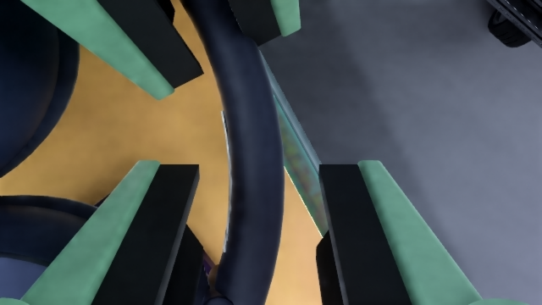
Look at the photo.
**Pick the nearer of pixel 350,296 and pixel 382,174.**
pixel 350,296

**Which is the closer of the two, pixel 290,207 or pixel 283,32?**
pixel 283,32

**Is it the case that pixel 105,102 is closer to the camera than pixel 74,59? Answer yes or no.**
no

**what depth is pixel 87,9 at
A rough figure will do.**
9 cm

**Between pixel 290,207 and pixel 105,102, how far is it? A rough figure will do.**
8 cm

